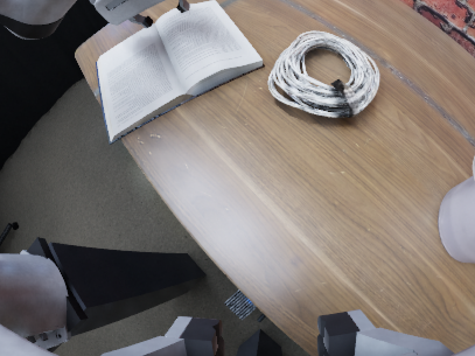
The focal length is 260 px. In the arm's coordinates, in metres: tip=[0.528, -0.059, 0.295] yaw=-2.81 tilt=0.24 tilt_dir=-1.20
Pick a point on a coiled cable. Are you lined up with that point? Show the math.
Coiled cable: at (293, 56)
Going straight down, the gripper lands at: (270, 273)
Offset right in the picture ≈ 0.052 m
Offset up in the picture ≈ 0.323 m
Picture right, in the arm's axes = (cos(yaw), sin(yaw)) = (cos(-2.81), sin(-2.81)) = (-0.946, -0.326)
Picture up, in the arm's axes = (-sin(yaw), cos(yaw)) = (0.326, -0.946)
Move = offset right × picture right + offset up × picture up = 0.052 × (-0.946, -0.326) + 0.323 × (0.326, -0.946) = (0.056, -0.323) m
Goal = tip + move = (0.528, -0.059) + (0.056, -0.323) = (0.584, -0.382) m
Distance to move = √(0.056² + (-0.323)²) = 0.328 m
Lined up (within 0.02 m)? 0.328 ≥ 0.02, so no
